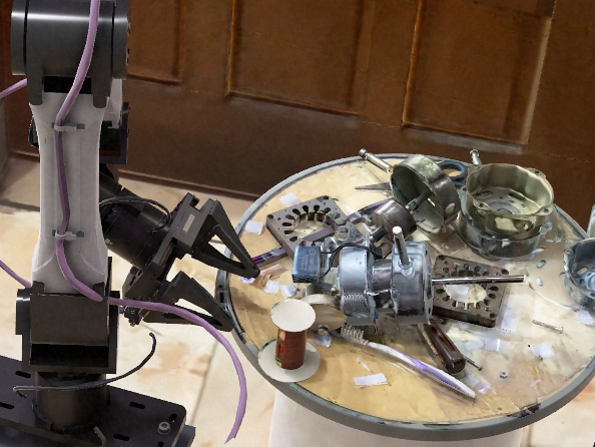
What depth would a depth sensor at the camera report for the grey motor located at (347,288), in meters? 1.83 metres
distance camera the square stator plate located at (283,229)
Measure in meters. 1.94 metres
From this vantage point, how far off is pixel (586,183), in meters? 2.57 metres
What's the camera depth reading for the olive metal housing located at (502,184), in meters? 2.00 metres
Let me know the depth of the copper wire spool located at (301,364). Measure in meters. 1.83 metres
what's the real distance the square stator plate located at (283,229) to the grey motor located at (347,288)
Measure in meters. 0.14 metres
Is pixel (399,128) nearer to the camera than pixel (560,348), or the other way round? Pixel (560,348)
